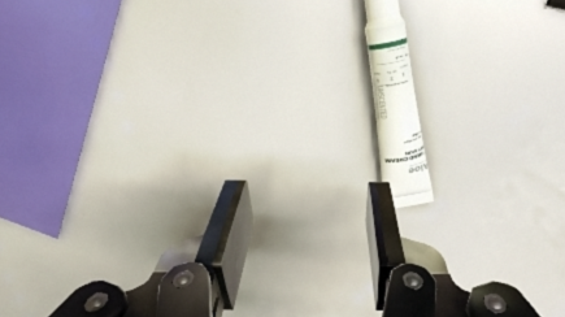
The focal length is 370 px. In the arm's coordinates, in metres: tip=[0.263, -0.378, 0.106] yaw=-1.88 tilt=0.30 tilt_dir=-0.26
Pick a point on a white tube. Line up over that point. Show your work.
White tube: at (399, 111)
Where the gripper would land: (321, 128)
Gap right in the picture ≈ 0.046 m
Gap up in the picture ≈ 0.016 m
Picture right, in the arm's axes = (cos(yaw), sin(yaw)) = (cos(-1.88), sin(-1.88)) = (-0.304, -0.953)
Picture up, in the arm's axes = (-sin(yaw), cos(yaw)) = (0.953, -0.304)
Move = gap right × picture right + gap up × picture up = 0.046 × (-0.304, -0.953) + 0.016 × (0.953, -0.304) = (0.001, -0.049) m
Target = tip + move = (0.263, -0.378) + (0.001, -0.049) = (0.264, -0.427) m
Length of the move = √(0.001² + (-0.049)²) = 0.049 m
Lined up already (within 0.02 m)? 0.049 ≥ 0.02, so no
